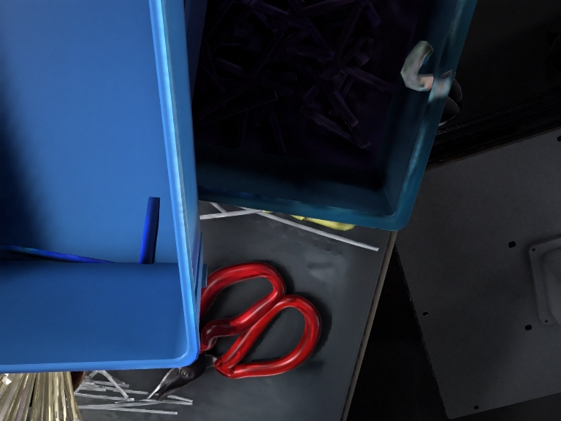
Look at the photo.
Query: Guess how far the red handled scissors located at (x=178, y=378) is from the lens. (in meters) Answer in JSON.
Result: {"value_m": 0.500}
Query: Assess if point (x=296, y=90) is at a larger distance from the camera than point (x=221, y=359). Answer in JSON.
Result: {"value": false}
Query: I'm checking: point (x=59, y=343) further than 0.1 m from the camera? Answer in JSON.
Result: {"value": true}
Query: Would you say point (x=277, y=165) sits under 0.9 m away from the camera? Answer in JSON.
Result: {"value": true}
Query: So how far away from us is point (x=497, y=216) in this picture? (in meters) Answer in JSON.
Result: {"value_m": 0.952}
